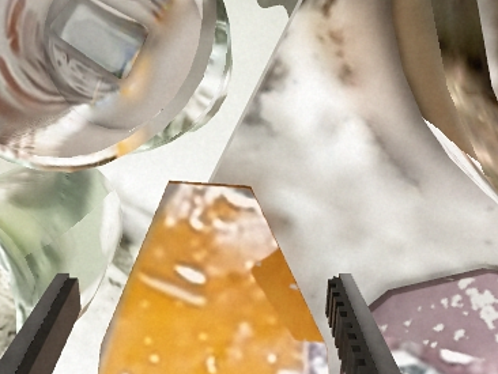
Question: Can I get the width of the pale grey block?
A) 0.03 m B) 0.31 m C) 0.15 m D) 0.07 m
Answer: D) 0.07 m

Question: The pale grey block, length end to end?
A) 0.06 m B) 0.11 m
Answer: B) 0.11 m

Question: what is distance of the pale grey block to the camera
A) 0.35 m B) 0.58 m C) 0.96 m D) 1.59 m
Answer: B) 0.58 m

